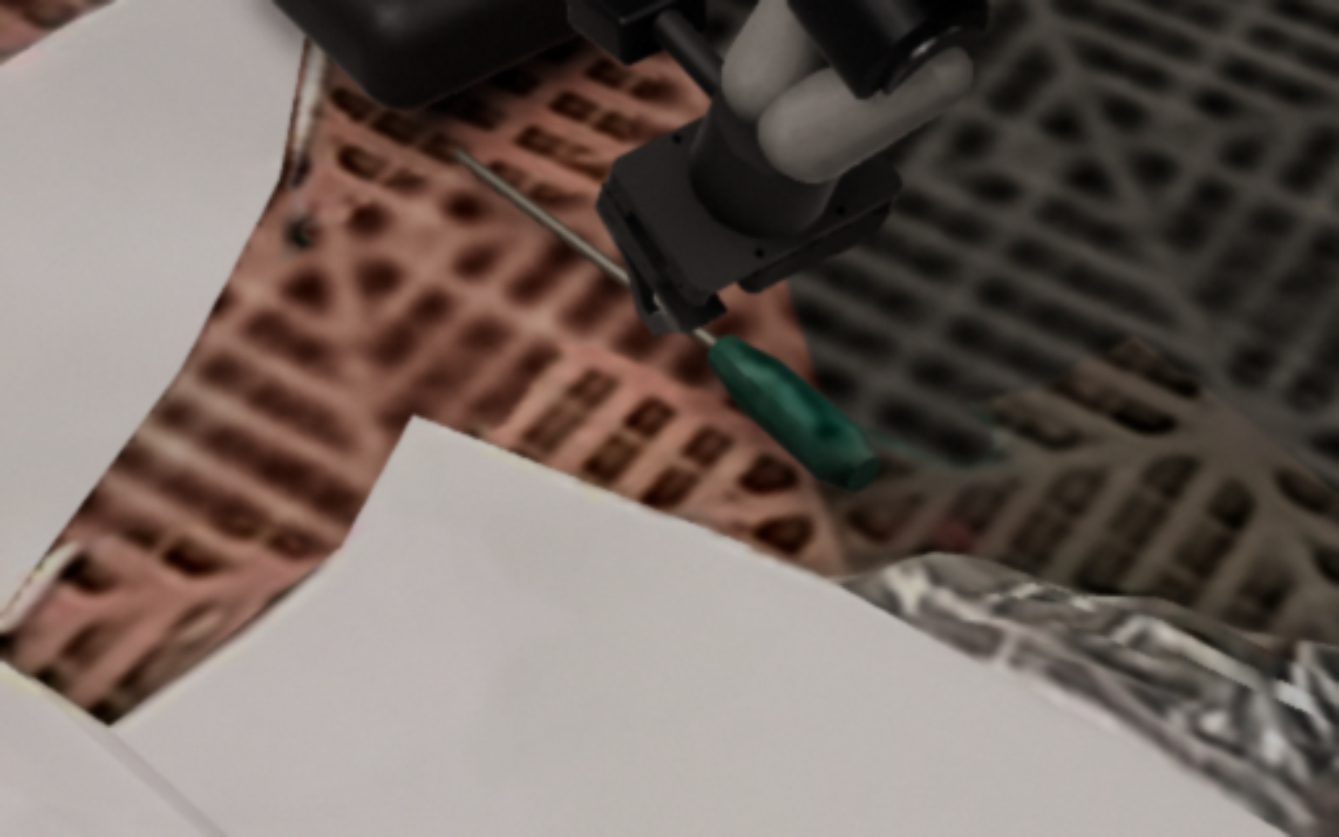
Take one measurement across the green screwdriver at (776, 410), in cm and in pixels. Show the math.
True size ≈ 2.9 cm
Opposite edges: (762, 428), (803, 379)
Size in pixels = √((803 - 762)² + (428 - 379)²) = 64 px
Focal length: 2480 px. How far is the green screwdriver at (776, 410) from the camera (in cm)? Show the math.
Distance = focal length × true size / size in pixels = 2480 × 2.9 / 64 = 112.4 cm
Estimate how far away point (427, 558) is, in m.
1.060
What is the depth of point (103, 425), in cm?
113.6
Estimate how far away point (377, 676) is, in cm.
102.0
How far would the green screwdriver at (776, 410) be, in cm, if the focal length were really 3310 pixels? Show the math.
Distance = focal length × true size / size in pixels = 3310 × 2.9 / 64 = 150.0 cm
